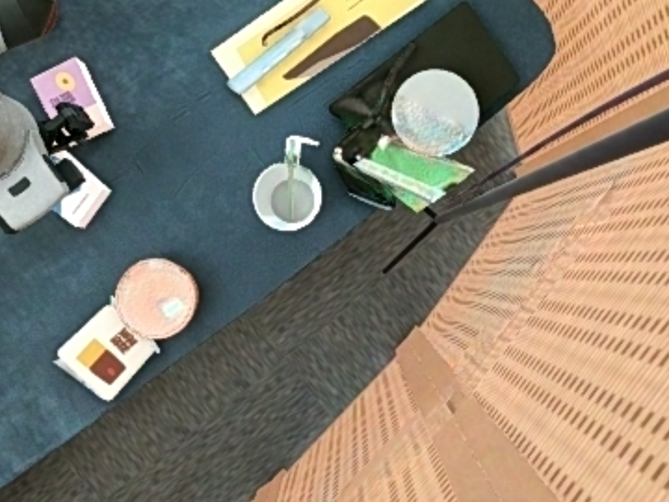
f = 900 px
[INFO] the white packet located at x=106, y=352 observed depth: 43.0 inches
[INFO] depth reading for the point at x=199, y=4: 44.0 inches
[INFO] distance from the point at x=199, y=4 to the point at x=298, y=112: 7.2 inches
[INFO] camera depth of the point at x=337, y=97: 44.0 inches
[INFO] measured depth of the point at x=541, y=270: 43.5 inches
